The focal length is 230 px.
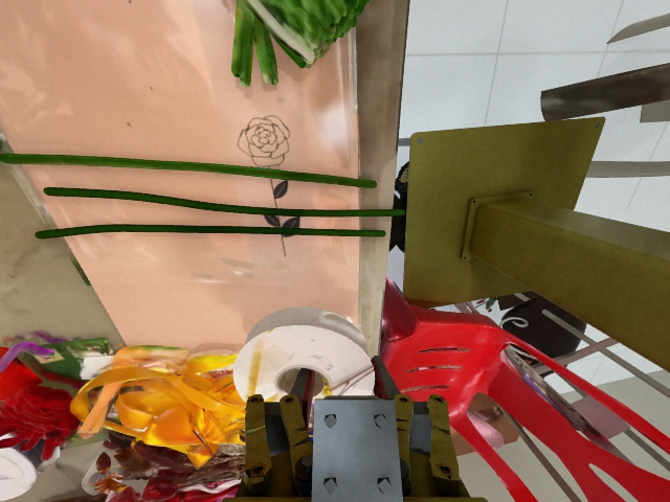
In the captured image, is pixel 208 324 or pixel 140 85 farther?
pixel 208 324

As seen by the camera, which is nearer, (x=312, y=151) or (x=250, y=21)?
(x=250, y=21)

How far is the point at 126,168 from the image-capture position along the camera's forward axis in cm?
19.4

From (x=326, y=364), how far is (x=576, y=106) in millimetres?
1092

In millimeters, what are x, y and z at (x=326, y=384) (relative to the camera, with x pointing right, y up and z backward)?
(-7, -103, -180)

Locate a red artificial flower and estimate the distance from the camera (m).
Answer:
(31, 418), 0.233 m

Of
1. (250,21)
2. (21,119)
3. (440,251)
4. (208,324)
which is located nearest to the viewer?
(250,21)

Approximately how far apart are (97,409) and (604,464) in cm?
90.2

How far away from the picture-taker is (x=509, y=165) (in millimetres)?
579

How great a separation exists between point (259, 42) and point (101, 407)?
379mm

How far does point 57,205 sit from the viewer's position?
0.651ft

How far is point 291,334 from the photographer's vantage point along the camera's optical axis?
6.39 inches

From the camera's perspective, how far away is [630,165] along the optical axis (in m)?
0.781

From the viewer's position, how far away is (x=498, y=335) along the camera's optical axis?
63.3cm

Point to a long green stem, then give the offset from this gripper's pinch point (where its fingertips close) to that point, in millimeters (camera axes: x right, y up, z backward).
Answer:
(193, 167), offset (-125, 170, 5)

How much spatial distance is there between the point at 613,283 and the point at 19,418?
2.448 feet

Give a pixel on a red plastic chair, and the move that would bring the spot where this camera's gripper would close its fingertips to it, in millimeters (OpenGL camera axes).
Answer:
(564, 440), offset (539, -350, -354)

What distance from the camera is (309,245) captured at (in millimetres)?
244

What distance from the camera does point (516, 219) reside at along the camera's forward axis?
1.620 ft

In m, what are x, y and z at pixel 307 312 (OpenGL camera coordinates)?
(-0.022, -0.049, -0.186)
